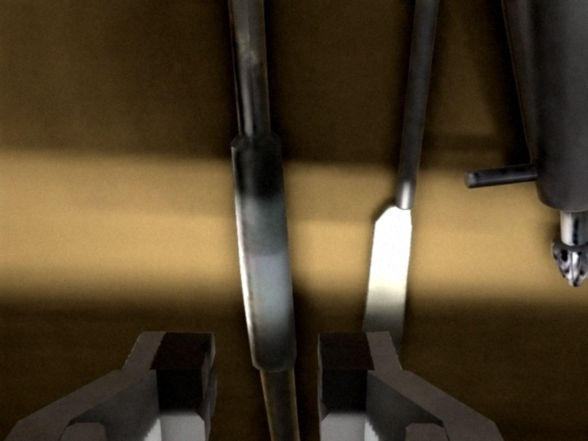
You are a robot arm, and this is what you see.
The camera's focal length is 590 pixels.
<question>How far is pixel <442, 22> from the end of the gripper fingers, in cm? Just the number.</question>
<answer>8.7</answer>
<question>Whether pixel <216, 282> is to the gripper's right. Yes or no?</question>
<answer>No.</answer>
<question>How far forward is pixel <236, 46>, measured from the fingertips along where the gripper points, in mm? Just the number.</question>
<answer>28</answer>
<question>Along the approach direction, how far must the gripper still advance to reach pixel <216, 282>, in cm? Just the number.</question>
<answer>5.1</answer>
